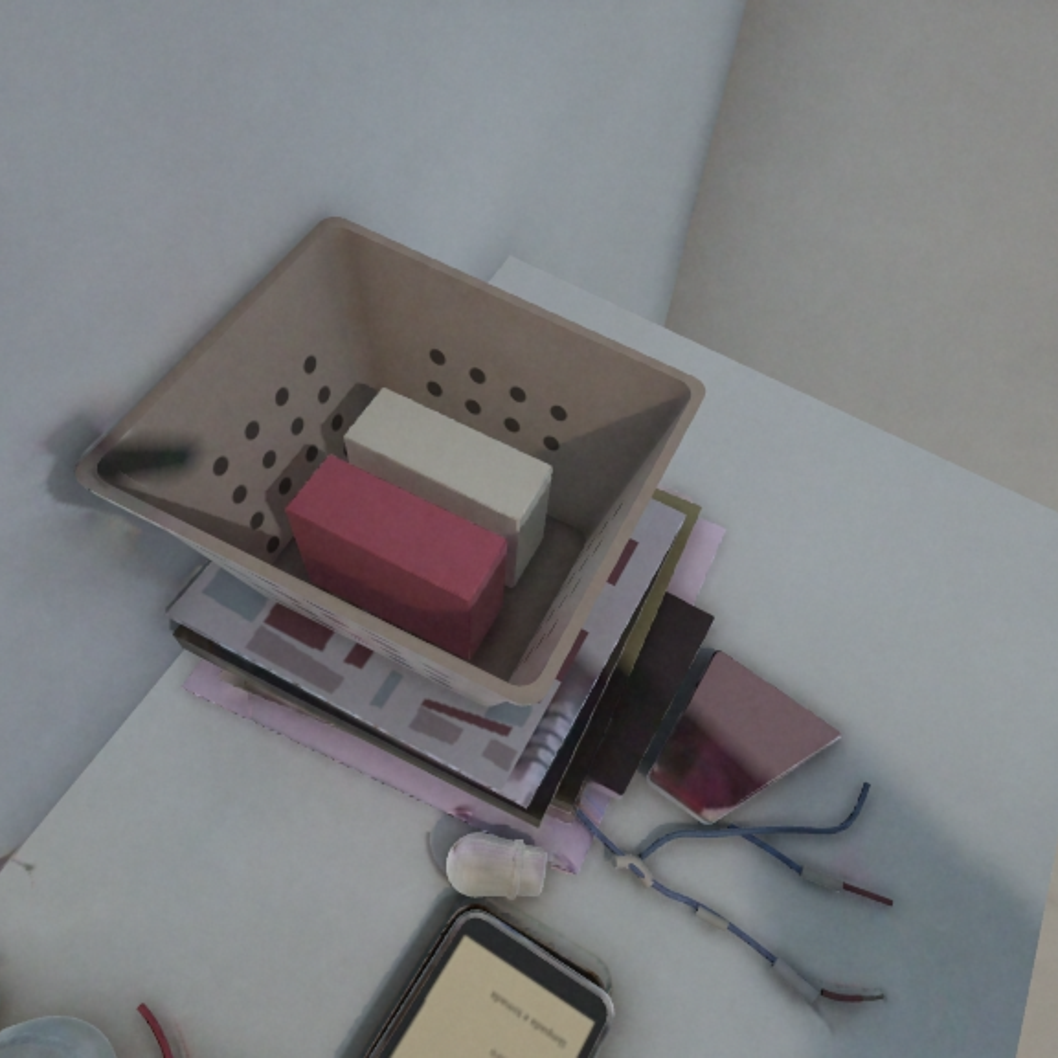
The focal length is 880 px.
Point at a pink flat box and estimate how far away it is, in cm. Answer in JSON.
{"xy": [722, 724], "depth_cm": 47.2}
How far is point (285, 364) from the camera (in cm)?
40.2
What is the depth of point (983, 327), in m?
1.11
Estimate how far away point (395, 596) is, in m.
0.40
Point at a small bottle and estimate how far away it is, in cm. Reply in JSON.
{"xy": [504, 871], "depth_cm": 40.6}
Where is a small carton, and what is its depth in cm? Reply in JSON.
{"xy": [408, 574], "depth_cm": 37.4}
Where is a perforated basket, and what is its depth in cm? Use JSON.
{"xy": [605, 443], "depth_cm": 42.7}
